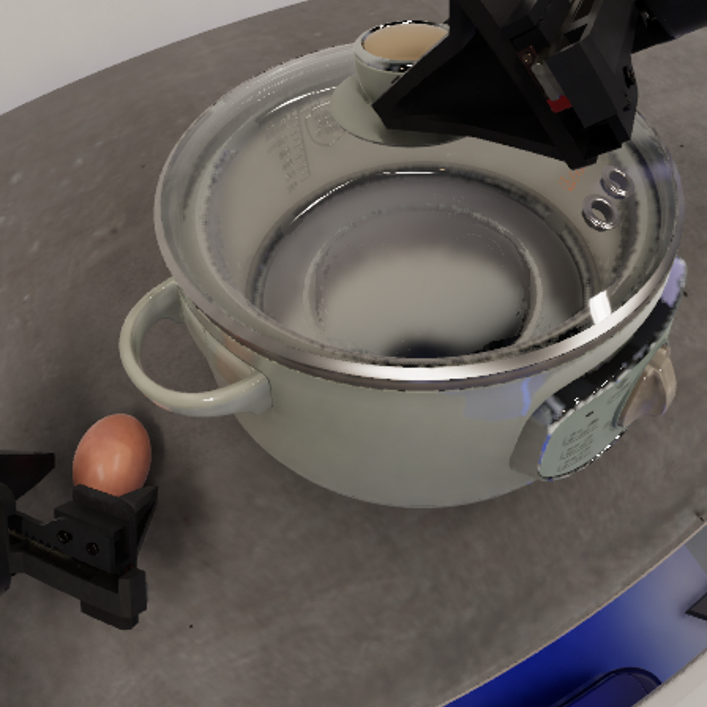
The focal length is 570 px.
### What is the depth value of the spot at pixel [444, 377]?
Roughly 169 mm.

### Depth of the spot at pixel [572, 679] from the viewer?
Maybe 828 mm.

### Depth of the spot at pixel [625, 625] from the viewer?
It's about 864 mm away.

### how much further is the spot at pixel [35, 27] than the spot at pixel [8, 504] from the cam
The gap is 368 mm.

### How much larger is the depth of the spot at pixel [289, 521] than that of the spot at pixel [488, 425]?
The gap is 97 mm.

